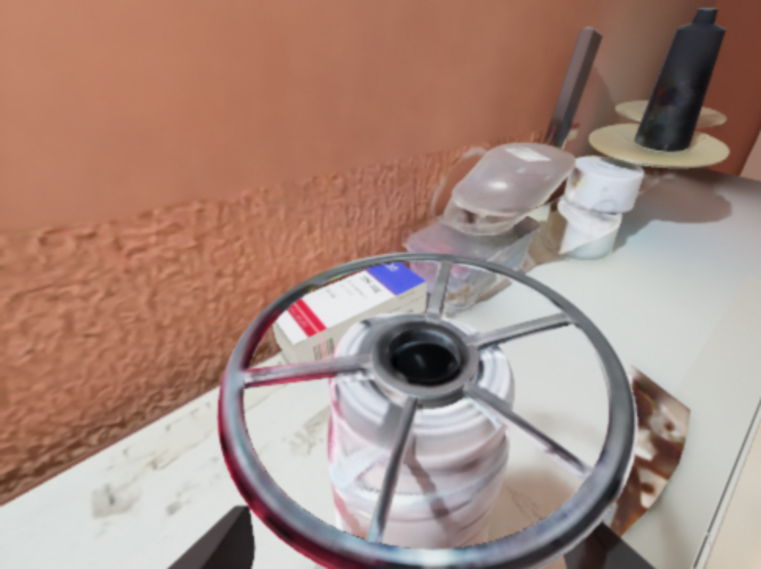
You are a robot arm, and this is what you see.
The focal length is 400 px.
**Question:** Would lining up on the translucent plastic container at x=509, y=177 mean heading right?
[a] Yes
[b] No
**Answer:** a

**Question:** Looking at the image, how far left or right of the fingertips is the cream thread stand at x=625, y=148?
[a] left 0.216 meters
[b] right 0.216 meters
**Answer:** b

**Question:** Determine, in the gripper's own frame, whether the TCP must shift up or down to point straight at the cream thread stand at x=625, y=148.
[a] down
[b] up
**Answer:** b

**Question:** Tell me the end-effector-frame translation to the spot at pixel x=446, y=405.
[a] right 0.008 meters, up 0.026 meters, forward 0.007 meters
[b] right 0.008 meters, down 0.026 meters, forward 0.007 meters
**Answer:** a

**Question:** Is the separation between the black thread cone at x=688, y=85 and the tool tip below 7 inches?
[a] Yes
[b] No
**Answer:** b

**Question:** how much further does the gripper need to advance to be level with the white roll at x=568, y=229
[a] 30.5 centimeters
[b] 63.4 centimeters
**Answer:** a

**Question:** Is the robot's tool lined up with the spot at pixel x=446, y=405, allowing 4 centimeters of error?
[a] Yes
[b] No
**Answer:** a

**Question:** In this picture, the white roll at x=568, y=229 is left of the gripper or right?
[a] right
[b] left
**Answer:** a

